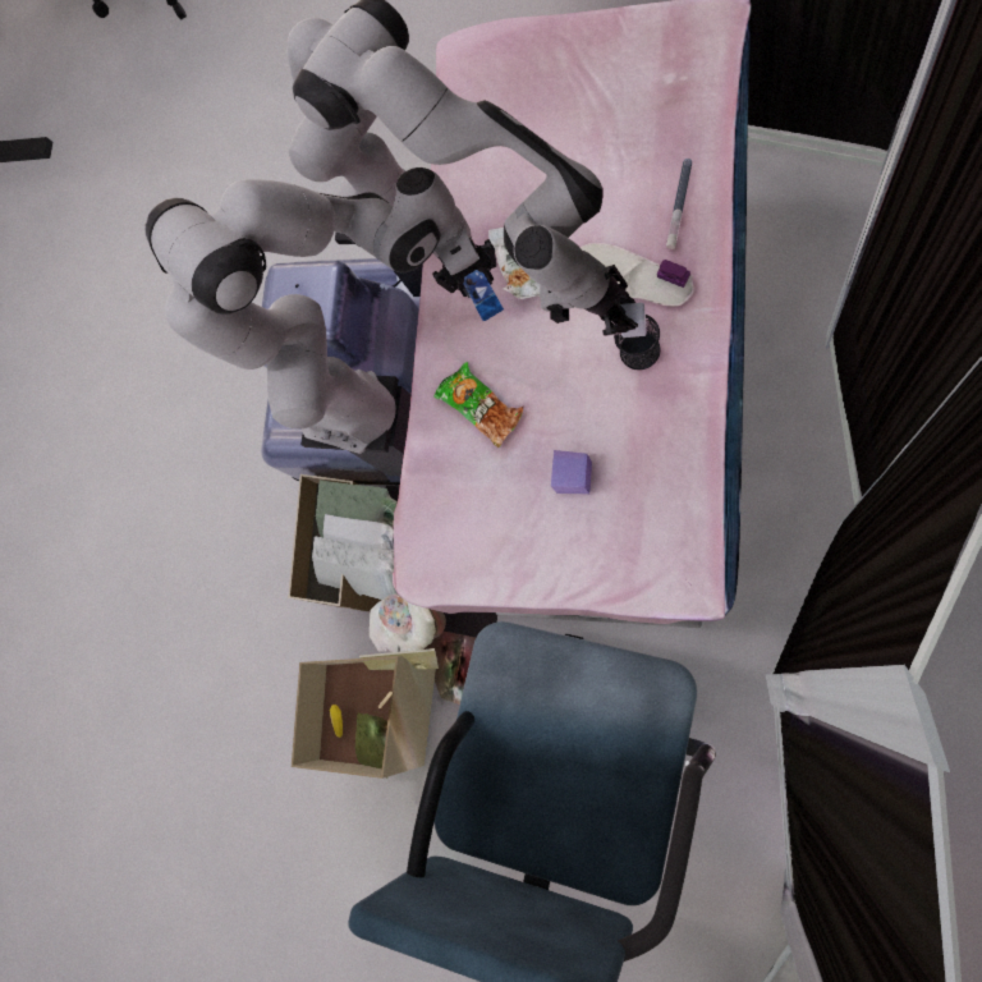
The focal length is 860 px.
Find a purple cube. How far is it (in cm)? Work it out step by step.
Pixel: (578, 466)
Edge pixels: (570, 493), (572, 451)
Size in pixels = sqrt((572 - 570)**2 + (493 - 451)**2) = 42 px
True size ~ 8.7 cm
Distance = focal length * true size / size in pixels = 860 * 8.7 / 42 = 178.1 cm
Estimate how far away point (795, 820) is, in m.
1.784
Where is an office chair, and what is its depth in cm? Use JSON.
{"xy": [597, 743], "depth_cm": 195.4}
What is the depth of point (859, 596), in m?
1.160
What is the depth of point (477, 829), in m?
1.974
